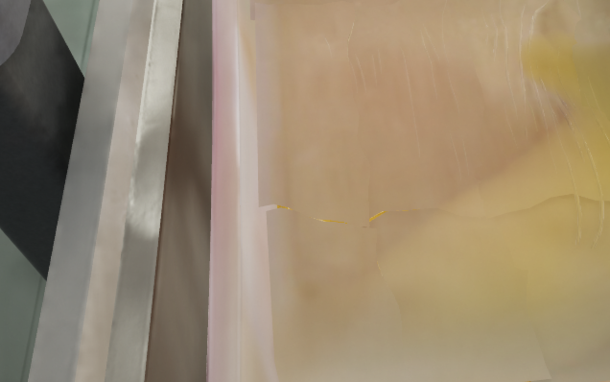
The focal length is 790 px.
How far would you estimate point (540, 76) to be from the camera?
0.573 metres

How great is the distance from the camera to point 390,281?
0.503 meters

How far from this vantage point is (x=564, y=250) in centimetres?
49.9

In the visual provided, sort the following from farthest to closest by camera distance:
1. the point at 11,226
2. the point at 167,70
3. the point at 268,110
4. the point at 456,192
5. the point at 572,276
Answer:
the point at 11,226 → the point at 167,70 → the point at 268,110 → the point at 456,192 → the point at 572,276

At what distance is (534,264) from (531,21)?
0.669ft

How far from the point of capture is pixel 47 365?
513 millimetres

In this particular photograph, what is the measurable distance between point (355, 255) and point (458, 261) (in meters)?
0.067

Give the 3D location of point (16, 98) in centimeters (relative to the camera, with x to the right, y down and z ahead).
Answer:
(-21.7, -7.0, 59.2)

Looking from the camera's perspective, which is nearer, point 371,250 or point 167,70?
point 371,250

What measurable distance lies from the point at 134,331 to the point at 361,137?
8.16 inches

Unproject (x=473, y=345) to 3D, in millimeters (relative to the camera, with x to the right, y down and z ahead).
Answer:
(99, 91, 463)

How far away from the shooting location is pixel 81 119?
0.632m

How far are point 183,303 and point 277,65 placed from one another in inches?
7.91

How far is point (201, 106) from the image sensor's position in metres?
0.752

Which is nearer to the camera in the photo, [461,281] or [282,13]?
[461,281]

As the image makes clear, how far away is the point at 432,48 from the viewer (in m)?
0.598

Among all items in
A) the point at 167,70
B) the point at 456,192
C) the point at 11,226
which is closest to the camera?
the point at 456,192

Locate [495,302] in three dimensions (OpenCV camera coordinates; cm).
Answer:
(11.7, 6.9, 48.4)

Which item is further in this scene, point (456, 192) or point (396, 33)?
point (396, 33)

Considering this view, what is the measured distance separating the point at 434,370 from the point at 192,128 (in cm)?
34.9

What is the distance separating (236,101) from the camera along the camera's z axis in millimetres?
560

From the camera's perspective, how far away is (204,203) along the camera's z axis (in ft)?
2.376

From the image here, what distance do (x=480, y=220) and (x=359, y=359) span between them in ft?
0.422
